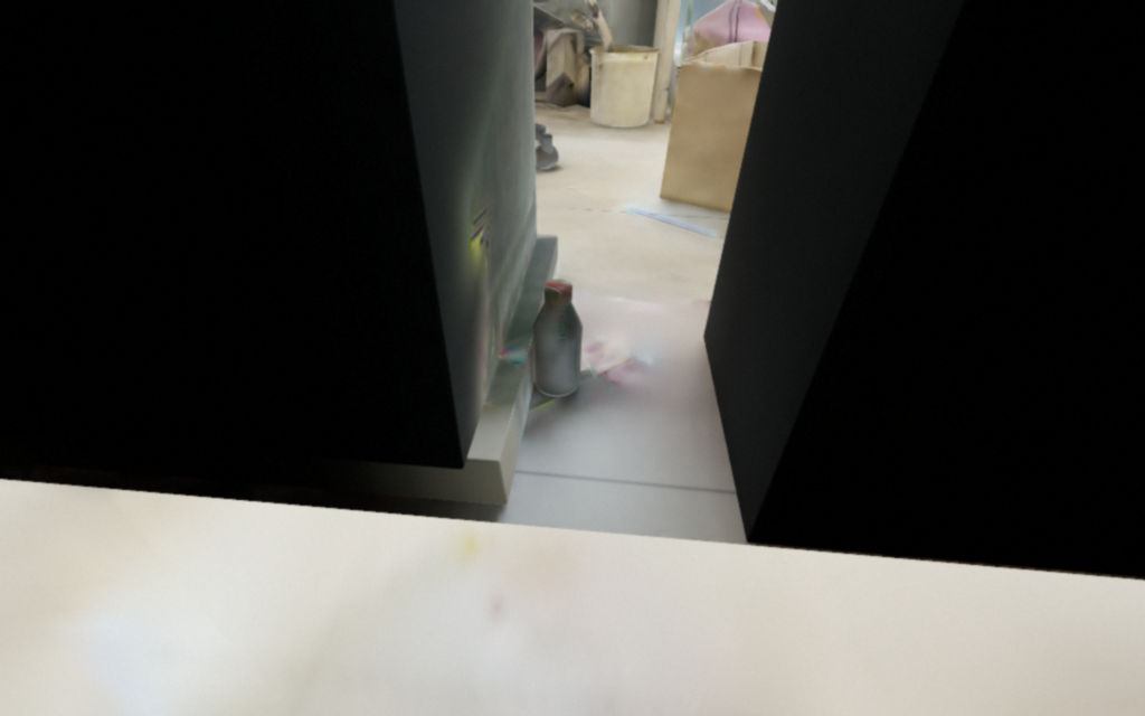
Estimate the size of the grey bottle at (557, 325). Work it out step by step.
True span ≈ 12.9 cm
Edges: (557, 279), (557, 397)
Span in the image = 397 - 279 = 118 px
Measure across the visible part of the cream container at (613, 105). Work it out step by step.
True span ≈ 17.8 cm
Edges: (591, 85), (652, 85)
Span in the image = 652 - 591 = 61 px
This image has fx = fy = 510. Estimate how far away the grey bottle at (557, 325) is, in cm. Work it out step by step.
Depth = focal length · true span / span in the image = 510 · 12.9 / 118 = 55.8 cm
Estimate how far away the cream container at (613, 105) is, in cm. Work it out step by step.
Depth = focal length · true span / span in the image = 510 · 17.8 / 61 = 148.8 cm
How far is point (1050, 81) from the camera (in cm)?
21.6
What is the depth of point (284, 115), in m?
0.255
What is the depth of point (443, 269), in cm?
32.1
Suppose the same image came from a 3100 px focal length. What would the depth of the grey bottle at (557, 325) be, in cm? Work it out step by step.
Depth = focal length · true span / span in the image = 3100 · 12.9 / 118 = 338.9 cm
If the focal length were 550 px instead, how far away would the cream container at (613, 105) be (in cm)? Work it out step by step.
Depth = focal length · true span / span in the image = 550 · 17.8 / 61 = 160.5 cm
